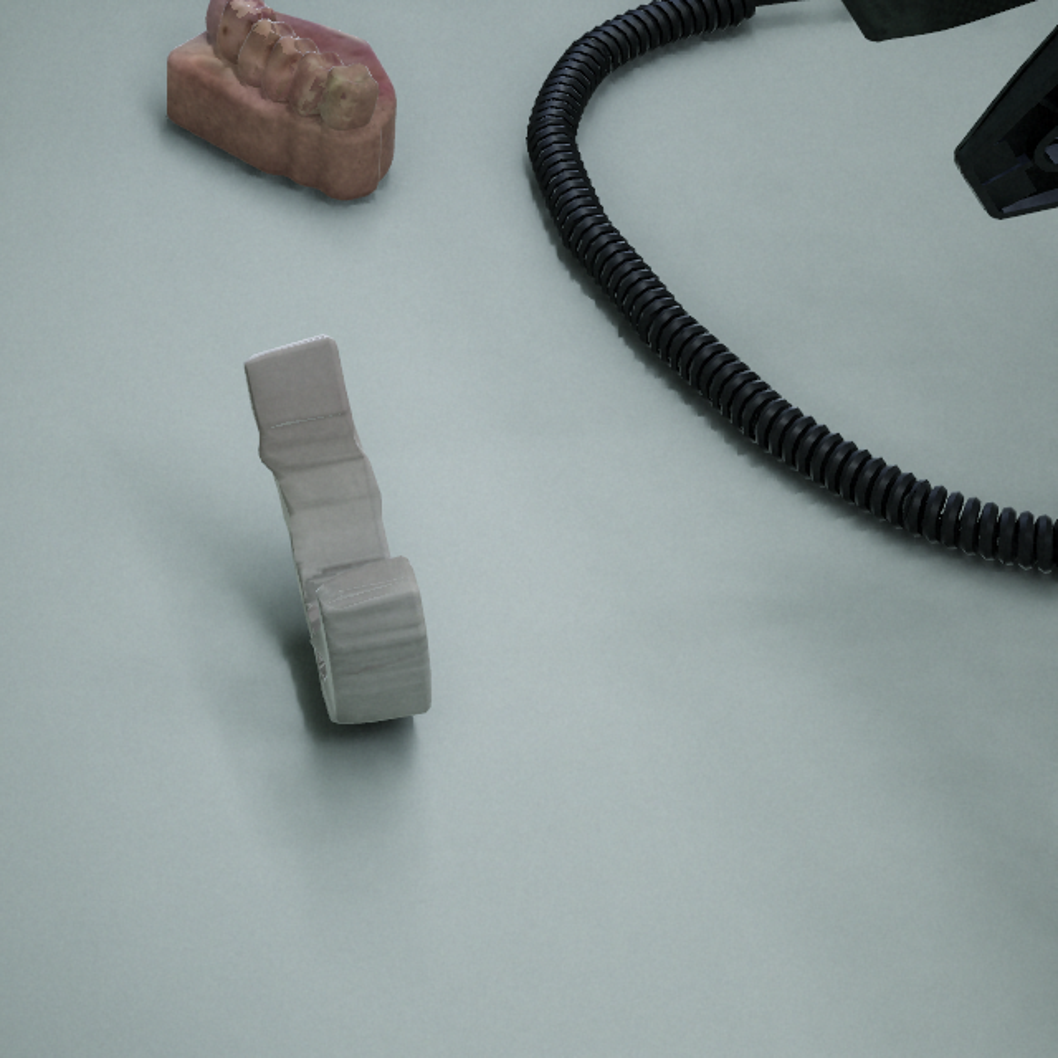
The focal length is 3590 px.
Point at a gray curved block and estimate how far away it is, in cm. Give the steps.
Pixel: (329, 528)
Edge pixels: (291, 344), (391, 718)
Size in the image = √((391 - 291)² + (718 - 344)²) = 387 px
Physical size ≈ 6.7 cm
Distance from the camera = focal length × physical size / size in the image = 3590 × 6.7 / 387 = 62.2 cm
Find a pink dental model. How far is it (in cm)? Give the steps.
Pixel: (301, 76)
Edge pixels: (171, 50), (394, 136)
Size in the image = √((394 - 171)² + (136 - 50)²) = 239 px
Physical size ≈ 5.1 cm
Distance from the camera = focal length × physical size / size in the image = 3590 × 5.1 / 239 = 76.6 cm
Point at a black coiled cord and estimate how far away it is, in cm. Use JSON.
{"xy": [774, 430], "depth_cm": 66.2}
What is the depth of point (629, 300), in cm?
69.3
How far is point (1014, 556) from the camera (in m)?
0.645
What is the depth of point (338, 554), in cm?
61.0
